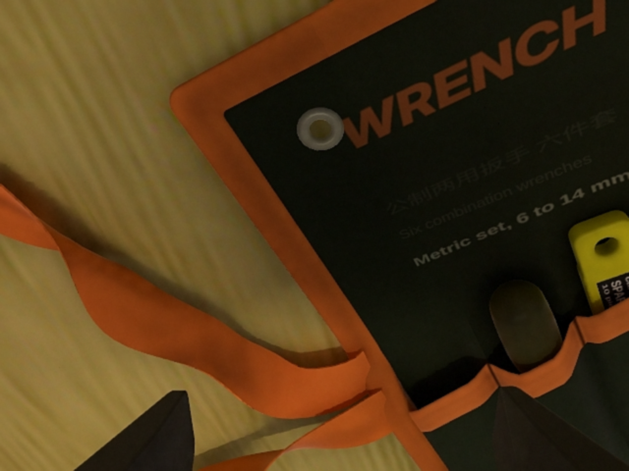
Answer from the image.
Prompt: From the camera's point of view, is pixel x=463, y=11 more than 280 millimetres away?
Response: no

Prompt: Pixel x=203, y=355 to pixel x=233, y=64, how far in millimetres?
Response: 81

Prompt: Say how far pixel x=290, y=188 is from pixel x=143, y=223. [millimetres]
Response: 42

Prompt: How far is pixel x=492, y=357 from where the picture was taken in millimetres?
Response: 184

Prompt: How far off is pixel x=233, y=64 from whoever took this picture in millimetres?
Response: 136

